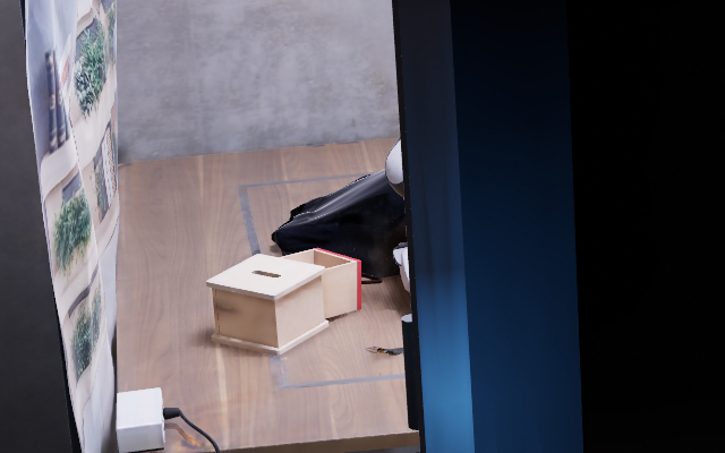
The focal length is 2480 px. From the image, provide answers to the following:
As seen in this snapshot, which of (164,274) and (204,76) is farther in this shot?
(204,76)

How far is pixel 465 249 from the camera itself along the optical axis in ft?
8.155

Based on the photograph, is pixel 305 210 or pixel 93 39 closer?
pixel 93 39

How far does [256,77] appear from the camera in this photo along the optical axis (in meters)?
5.195

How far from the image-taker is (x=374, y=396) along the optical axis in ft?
13.119

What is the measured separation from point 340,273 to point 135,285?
0.443 metres

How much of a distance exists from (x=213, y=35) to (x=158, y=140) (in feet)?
0.842

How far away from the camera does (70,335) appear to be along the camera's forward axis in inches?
145.76

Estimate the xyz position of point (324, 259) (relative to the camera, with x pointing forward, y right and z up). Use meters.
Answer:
(4.383, -0.067, -0.059)

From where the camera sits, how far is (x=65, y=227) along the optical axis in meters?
3.641

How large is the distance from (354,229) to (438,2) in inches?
83.45

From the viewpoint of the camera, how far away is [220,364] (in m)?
4.167

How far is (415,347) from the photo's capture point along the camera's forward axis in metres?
2.508

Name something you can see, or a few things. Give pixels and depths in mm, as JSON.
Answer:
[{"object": "light wooden box", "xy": [256, 298], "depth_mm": 4178}, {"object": "white power outlet box", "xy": [144, 422], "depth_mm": 3847}]

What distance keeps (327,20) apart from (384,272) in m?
0.854

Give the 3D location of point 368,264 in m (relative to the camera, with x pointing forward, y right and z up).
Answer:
(4.487, 0.011, -0.069)

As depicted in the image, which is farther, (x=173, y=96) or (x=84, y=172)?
(x=173, y=96)

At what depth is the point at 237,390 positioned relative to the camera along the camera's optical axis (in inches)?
159.85
